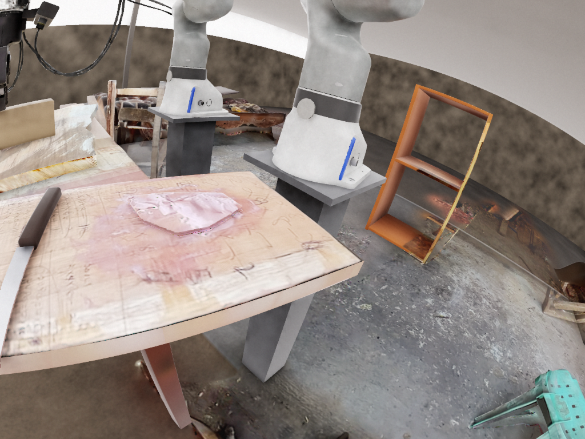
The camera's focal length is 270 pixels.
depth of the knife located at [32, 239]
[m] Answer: 0.136 m
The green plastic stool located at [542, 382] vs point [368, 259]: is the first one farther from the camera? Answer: nope
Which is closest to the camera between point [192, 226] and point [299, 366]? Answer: point [192, 226]
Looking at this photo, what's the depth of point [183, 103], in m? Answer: 0.658 m
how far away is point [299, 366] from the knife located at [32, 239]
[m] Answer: 0.980 m
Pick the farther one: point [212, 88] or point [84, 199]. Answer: point [212, 88]
